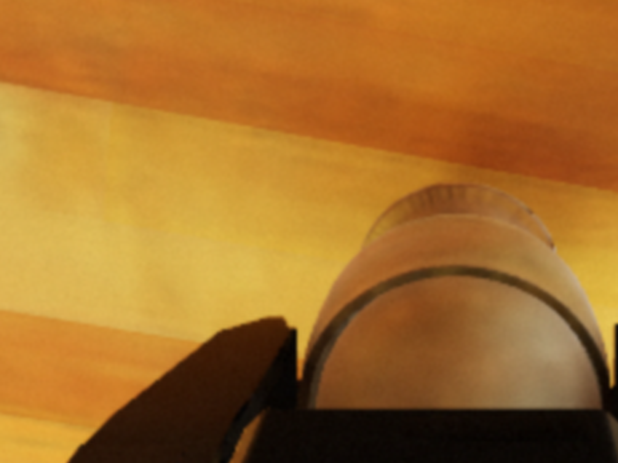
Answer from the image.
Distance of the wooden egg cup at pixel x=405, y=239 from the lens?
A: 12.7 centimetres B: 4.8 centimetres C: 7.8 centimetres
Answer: A: 12.7 centimetres
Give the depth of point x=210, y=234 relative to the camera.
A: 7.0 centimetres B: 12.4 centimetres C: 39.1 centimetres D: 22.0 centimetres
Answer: D: 22.0 centimetres
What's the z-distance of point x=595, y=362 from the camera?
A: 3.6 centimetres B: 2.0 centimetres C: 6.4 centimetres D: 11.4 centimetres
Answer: D: 11.4 centimetres
